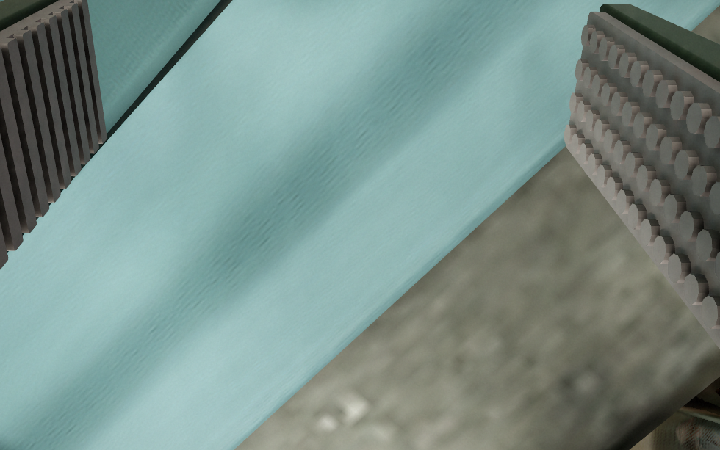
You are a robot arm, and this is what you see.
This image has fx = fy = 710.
Ranking pixel column 690, row 227 and pixel column 243, row 196 by depth, the farther comes out as pixel column 243, row 196.
The estimated depth of pixel column 317, row 11 from the camera is 7 inches.
From the viewpoint of this photo, pixel column 221, row 169 is 7 inches away.
